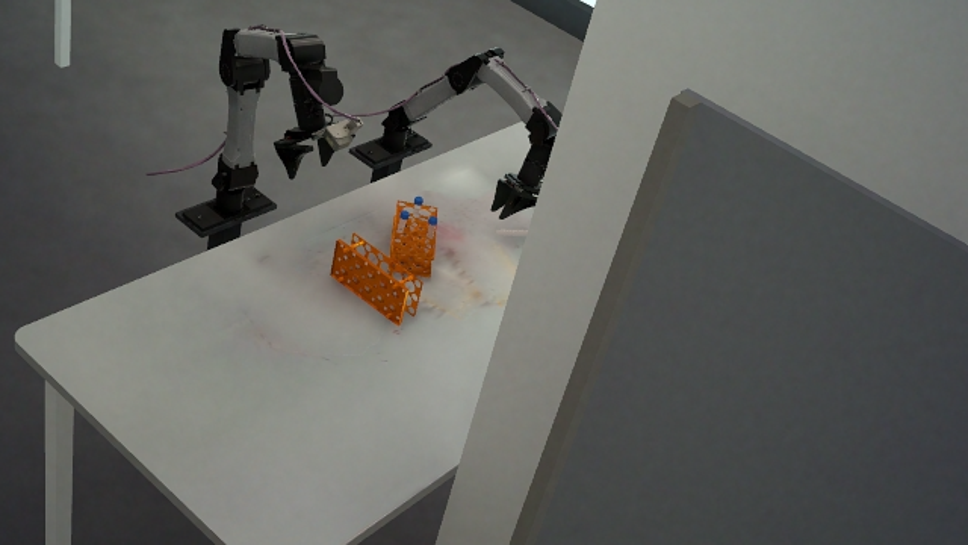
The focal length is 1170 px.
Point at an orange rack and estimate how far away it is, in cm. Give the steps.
Pixel: (357, 258)
Edges: (336, 248), (416, 308)
Size in the image = √((416 − 336)² + (308 − 248)²) = 100 px
Actual size ≈ 22.7 cm
Distance = focal length × actual size ÷ size in the image = 1170 × 22.7 ÷ 100 = 265.6 cm
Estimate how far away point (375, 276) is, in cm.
255.5
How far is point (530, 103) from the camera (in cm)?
274.6
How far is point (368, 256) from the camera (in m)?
2.621
